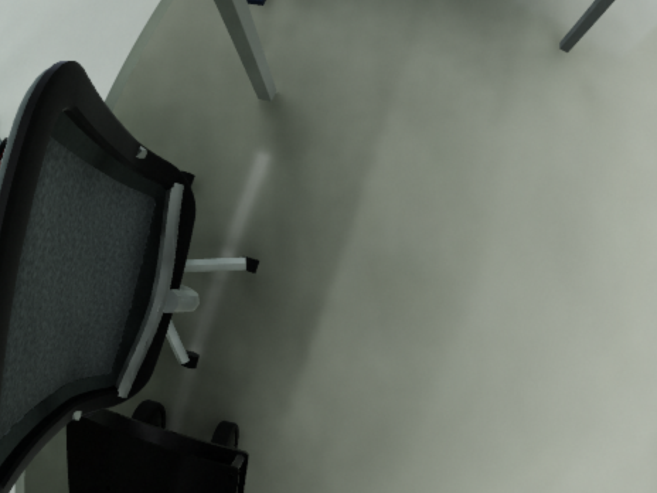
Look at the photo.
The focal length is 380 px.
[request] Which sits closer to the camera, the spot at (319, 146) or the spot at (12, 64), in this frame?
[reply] The spot at (12, 64)
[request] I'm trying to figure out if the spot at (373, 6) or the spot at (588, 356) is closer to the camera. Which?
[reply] The spot at (588, 356)
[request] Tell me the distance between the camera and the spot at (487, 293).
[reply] 110.4cm
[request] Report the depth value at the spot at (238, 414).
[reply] 108.5cm
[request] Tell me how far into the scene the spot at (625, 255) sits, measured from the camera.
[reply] 110.0cm
